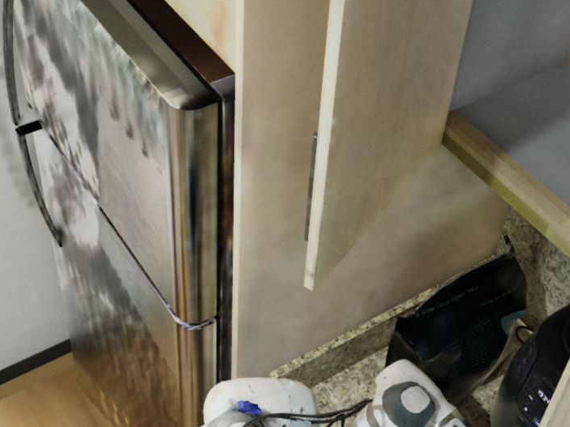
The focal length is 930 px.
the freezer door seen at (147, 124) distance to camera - 139 centimeters
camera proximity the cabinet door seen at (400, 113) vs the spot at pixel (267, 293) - The cabinet door seen at (400, 113)
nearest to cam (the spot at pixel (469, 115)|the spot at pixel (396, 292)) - The spot at pixel (469, 115)
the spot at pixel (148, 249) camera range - 163 centimeters
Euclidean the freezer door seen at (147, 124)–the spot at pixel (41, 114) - 64 centimeters
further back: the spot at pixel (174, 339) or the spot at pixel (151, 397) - The spot at pixel (151, 397)
